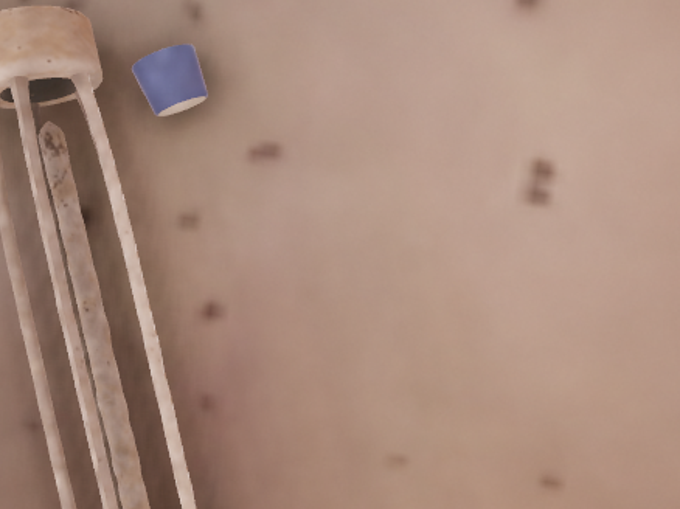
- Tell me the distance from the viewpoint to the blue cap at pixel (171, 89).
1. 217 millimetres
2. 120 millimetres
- 1
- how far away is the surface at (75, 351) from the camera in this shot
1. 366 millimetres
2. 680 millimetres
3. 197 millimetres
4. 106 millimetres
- 3
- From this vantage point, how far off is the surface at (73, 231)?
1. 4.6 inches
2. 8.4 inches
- 2
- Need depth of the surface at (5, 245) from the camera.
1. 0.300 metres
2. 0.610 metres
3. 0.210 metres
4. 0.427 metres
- 3
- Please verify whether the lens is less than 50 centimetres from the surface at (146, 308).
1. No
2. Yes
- 2
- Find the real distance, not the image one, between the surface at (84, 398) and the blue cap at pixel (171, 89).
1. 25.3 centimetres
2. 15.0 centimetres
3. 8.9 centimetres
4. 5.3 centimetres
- 3
